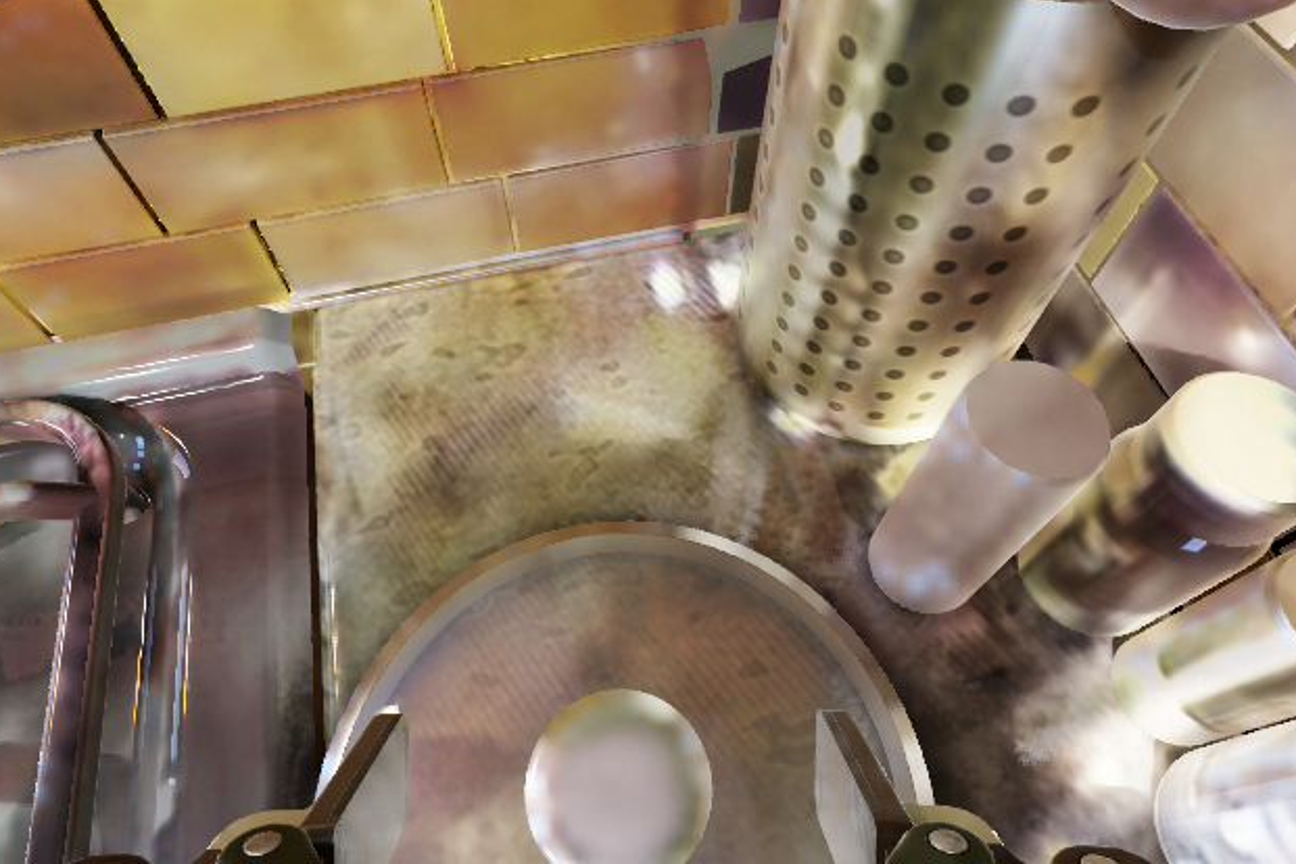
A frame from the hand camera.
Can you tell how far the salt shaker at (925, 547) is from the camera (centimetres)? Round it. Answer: 24
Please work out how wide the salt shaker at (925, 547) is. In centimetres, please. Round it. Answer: 4
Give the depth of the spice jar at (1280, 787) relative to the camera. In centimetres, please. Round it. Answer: 20
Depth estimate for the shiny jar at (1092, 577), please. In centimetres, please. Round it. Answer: 25
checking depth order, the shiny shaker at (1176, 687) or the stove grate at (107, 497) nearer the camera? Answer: shiny shaker
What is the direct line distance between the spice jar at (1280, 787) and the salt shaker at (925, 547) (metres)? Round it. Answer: 0.10
